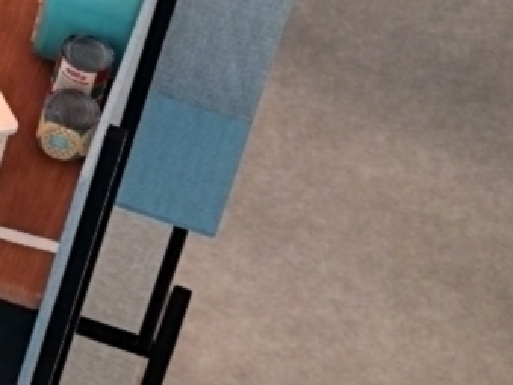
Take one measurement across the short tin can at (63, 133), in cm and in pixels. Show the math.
Real size ≈ 8.3 cm
Opposite edges: (55, 159), (78, 91)
Size in the image = √((78 - 55)² + (159 - 91)²) = 72 px
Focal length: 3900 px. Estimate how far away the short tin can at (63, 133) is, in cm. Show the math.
Distance from the camera = focal length × real size / size in the image = 3900 × 8.3 / 72 = 449.6 cm
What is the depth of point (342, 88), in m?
5.657
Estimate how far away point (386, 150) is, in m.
5.580
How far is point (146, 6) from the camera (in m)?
4.256
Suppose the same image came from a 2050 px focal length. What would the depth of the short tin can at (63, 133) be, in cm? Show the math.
Distance from the camera = focal length × real size / size in the image = 2050 × 8.3 / 72 = 236.3 cm
